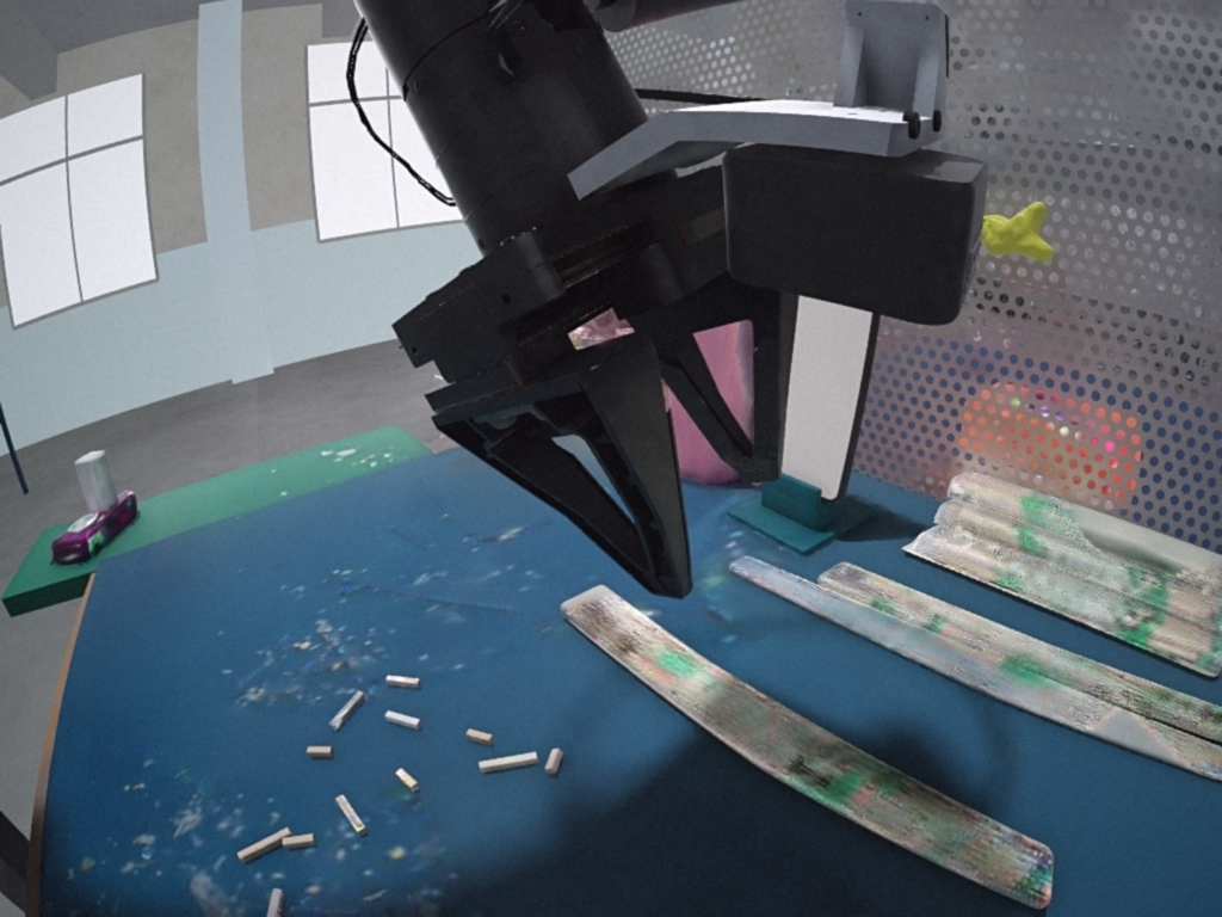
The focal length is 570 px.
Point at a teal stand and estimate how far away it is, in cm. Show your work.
Location: (775, 517)
Edges: (786, 546), (812, 485)
Span in the image = sqrt((812 - 786)**2 + (546 - 485)**2) = 66 px
Actual span ~ 4.2 cm
Distance from the camera = focal length * actual span / span in the image = 570 * 4.2 / 66 = 36.3 cm
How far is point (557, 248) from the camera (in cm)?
9.8
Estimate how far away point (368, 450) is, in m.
0.557
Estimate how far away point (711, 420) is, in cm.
19.2
